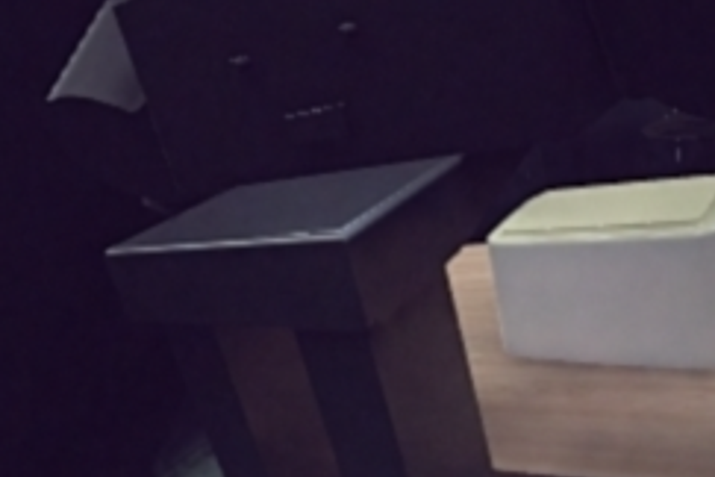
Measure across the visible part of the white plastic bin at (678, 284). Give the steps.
True size ≈ 20.6 cm
Edge pixels: (618, 185), (634, 364)
Size in the image = √((634 - 618)² + (364 - 185)²) = 180 px
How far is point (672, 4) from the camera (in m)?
0.254
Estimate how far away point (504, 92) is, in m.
0.290
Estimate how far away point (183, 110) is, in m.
0.407
